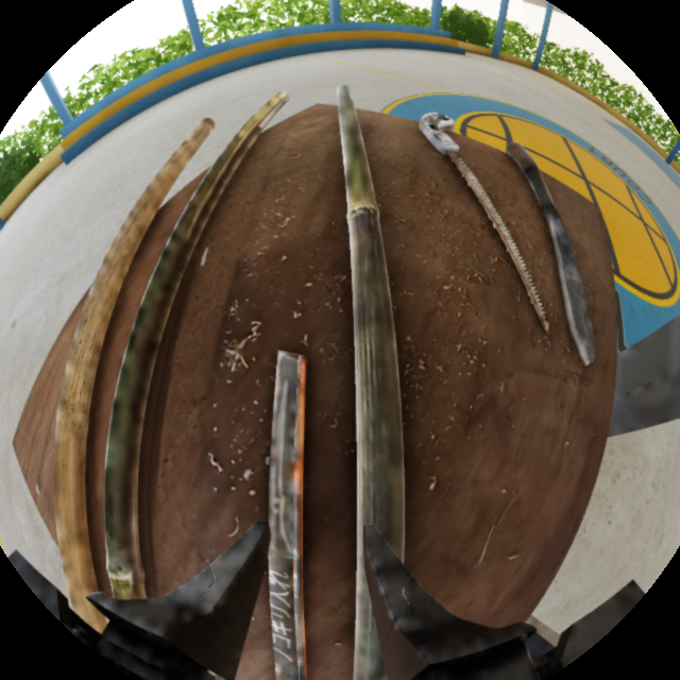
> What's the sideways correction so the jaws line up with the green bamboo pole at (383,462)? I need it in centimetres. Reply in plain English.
To line the gripper up with the green bamboo pole at (383,462), it needs to move 3.3 centimeters right.
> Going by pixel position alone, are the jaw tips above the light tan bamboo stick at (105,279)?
No.
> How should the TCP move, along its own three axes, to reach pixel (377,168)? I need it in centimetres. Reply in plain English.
For the jaws to reach pixel (377,168), they need to travel 5.5 centimeters right, 24.9 centimeters up and 22.8 centimeters forward.
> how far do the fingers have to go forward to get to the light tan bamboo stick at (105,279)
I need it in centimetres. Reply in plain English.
Ignoring sideways offset, the light tan bamboo stick is ahead of the fingertips along the tool axis by 12.4 centimeters.
